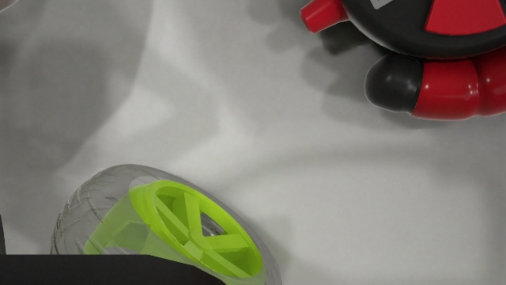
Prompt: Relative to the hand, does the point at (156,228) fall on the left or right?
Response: Measured against the claw, the point at (156,228) lies left.

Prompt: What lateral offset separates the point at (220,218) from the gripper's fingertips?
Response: The left-right offset of the point at (220,218) with respect to the end effector is 1.2cm left.

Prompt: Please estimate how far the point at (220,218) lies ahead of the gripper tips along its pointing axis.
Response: The axial distance from the jaws to the point at (220,218) is 8.0cm.

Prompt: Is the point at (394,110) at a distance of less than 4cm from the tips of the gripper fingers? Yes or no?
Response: No

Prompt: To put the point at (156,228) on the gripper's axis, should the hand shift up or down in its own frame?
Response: In the gripper's frame, pointing straight at the point at (156,228) requires the gripper to move down.

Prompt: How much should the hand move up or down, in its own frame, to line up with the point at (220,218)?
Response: In the gripper's frame, the vertical correction needed to align with the point at (220,218) is 2.8cm down.

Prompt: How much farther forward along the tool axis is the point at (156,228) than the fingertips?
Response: The approach-axis offset between the TCP and the point at (156,228) is 4.4cm.

